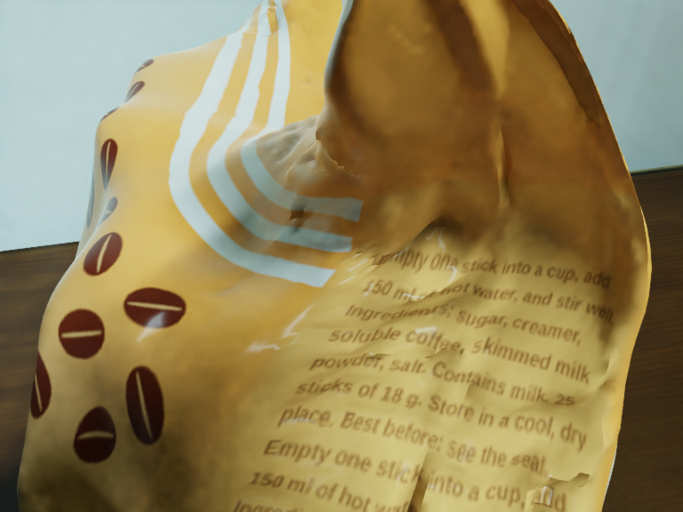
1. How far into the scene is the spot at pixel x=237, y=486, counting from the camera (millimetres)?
101 millimetres, roughly.
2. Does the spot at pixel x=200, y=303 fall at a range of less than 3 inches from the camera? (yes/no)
No.
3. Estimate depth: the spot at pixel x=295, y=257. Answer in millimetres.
I'd estimate 102 millimetres.
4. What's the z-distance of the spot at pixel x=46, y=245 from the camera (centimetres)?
36.9 centimetres, roughly.
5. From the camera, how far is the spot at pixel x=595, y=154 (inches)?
Maybe 2.5 inches.
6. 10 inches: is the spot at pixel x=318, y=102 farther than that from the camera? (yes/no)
No.
